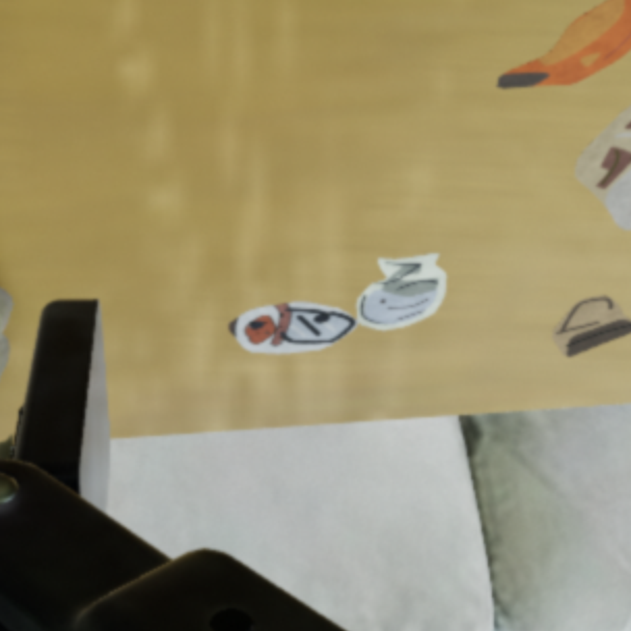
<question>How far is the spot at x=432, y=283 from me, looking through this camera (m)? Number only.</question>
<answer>0.621</answer>
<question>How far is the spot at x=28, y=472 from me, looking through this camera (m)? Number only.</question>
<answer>0.111</answer>
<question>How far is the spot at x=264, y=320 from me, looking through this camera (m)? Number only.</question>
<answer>0.624</answer>
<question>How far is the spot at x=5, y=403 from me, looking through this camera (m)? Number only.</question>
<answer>0.647</answer>
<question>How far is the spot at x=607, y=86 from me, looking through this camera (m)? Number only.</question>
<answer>0.529</answer>
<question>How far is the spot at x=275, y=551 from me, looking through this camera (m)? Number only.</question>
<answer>1.484</answer>
